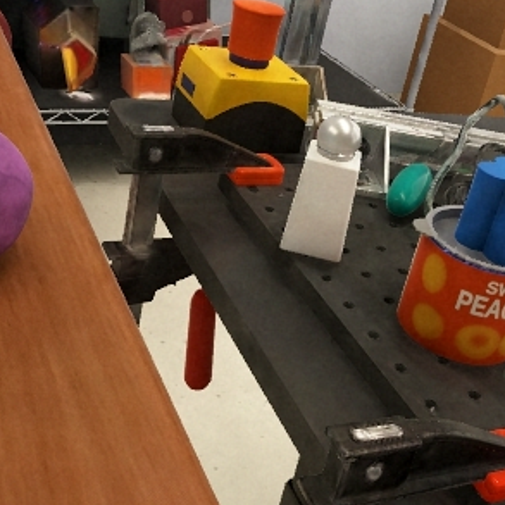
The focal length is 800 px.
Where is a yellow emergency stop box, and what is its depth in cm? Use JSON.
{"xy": [212, 97], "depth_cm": 55.4}
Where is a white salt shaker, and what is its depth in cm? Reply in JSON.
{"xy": [324, 183], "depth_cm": 43.0}
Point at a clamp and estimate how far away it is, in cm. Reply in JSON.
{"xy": [137, 259], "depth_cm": 50.0}
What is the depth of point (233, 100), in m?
0.56
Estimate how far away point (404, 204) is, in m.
0.50
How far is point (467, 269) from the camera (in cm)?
37.0
